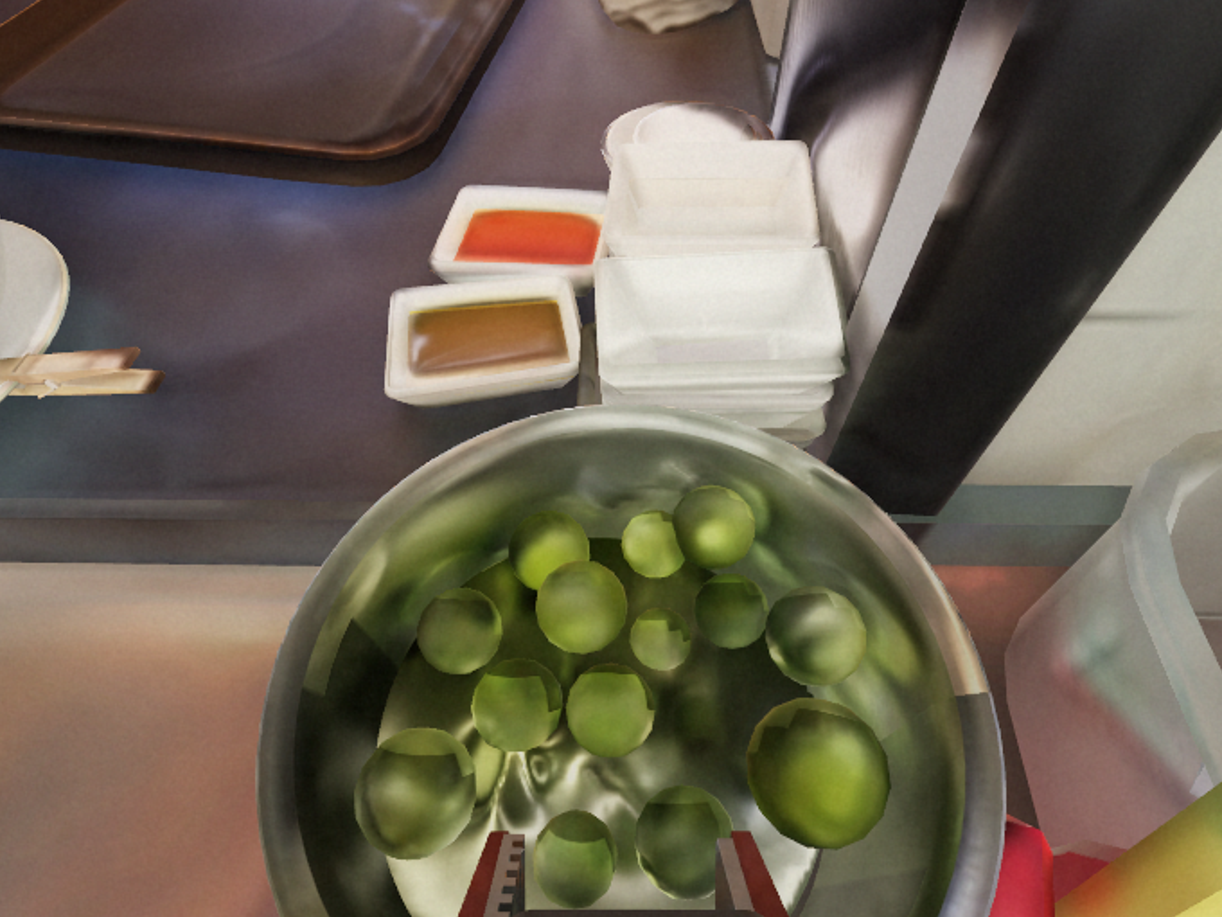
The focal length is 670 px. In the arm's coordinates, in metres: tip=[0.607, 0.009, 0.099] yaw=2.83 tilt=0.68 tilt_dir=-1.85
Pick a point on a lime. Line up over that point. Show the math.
Lime: pixel (811, 747)
Going straight down, the gripper lands at: (621, 891)
Error right in the image ≈ 0.043 m
Error up in the image ≈ 0.026 m
Image right, in the arm's axes = (cos(yaw), sin(yaw)) = (cos(2.83), sin(2.83)) = (-0.952, 0.307)
Image up, in the arm's axes = (-sin(yaw), cos(yaw)) = (-0.307, -0.952)
Move = error right × image right + error up × image up = 0.043 × (-0.952, 0.307) + 0.026 × (-0.307, -0.952) = (-0.049, -0.012) m
Target = tip + move = (0.607, 0.009) + (-0.049, -0.012) = (0.558, -0.003) m
Length of the move = √((-0.049)² + (-0.012)²) = 0.050 m
Already lined up (within 0.02 m)? 0.050 ≥ 0.02, so no
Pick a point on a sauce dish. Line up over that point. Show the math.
Sauce dish: pixel (779, 347)
Going straight down, the gripper lands at: (621, 891)
Error right in the image ≈ 0.058 m
Error up in the image ≈ 0.163 m
Image right, in the arm's axes = (cos(yaw), sin(yaw)) = (cos(2.83), sin(2.83)) = (-0.952, 0.307)
Image up, in the arm's axes = (-sin(yaw), cos(yaw)) = (-0.307, -0.952)
Move = error right × image right + error up × image up = 0.058 × (-0.952, 0.307) + 0.163 × (-0.307, -0.952) = (-0.105, -0.137) m
Target = tip + move = (0.607, 0.009) + (-0.105, -0.137) = (0.502, -0.128) m
Length of the move = √((-0.105)² + (-0.137)²) = 0.173 m
Already lined up (within 0.02 m)? 0.173 ≥ 0.02, so no
